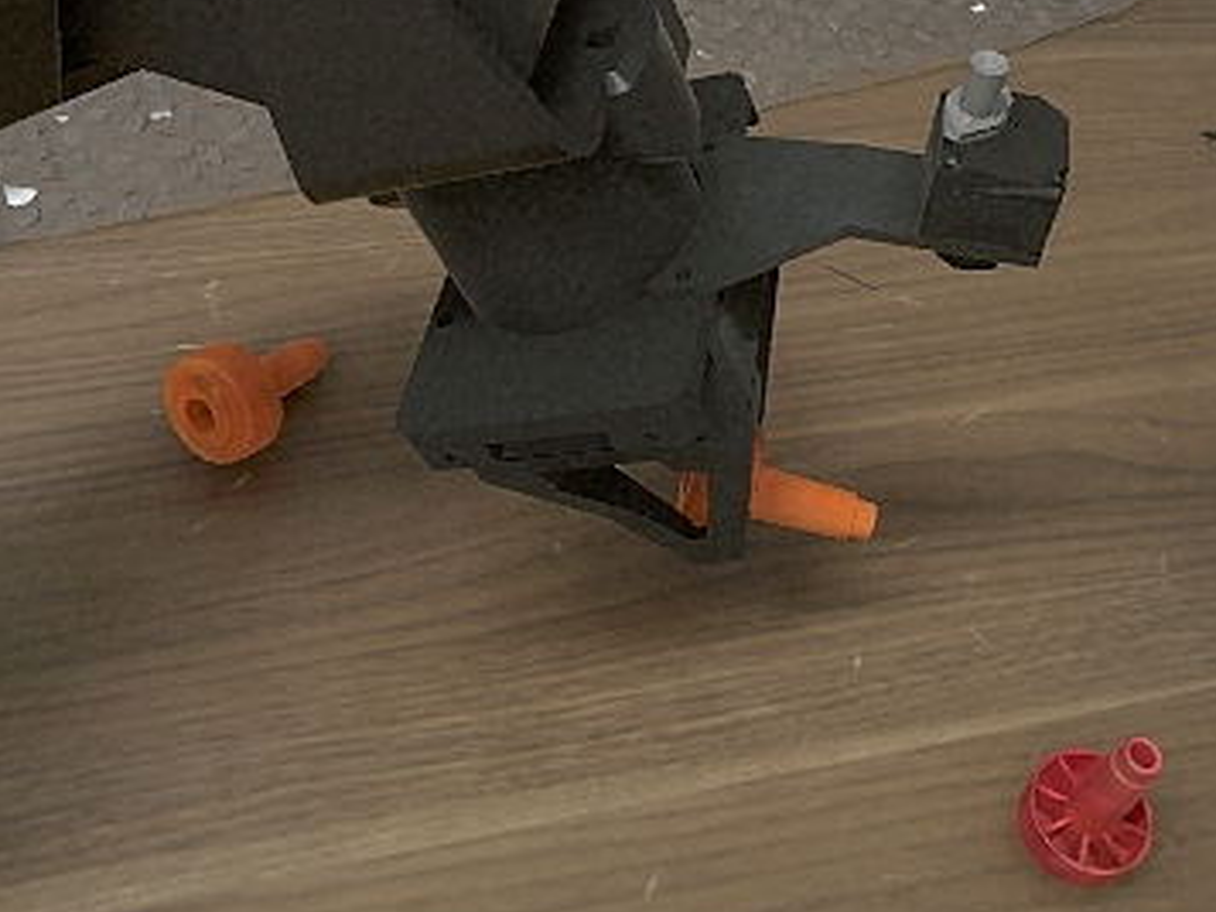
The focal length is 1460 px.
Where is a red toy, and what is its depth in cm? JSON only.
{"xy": [1087, 818], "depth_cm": 38.0}
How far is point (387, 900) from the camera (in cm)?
35.7
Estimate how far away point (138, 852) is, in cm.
35.4
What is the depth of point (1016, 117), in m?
0.287
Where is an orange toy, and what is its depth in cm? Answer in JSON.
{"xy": [807, 503], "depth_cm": 37.7}
